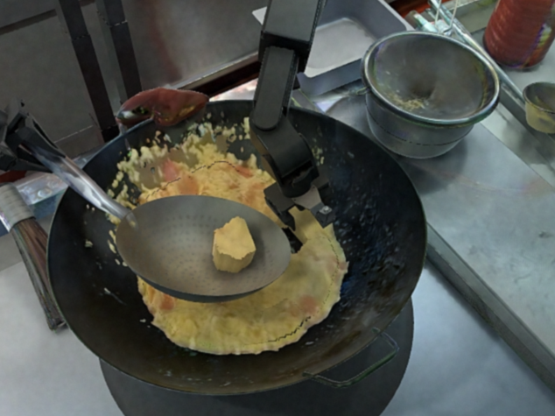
The depth of the black wok near x=382, y=216 is 95.5cm.
From the camera's viewpoint, the farther of the steel pot near x=406, y=129 and the large ladle near x=151, y=245 is the steel pot.
The camera's distance to point x=496, y=131 comes out to 135.9cm.
Judging by eye, the red lid jar near x=536, y=6 is 132.6cm from the camera.
The distance from the camera to the steel mesh strainer near x=453, y=82 is 122.8cm.
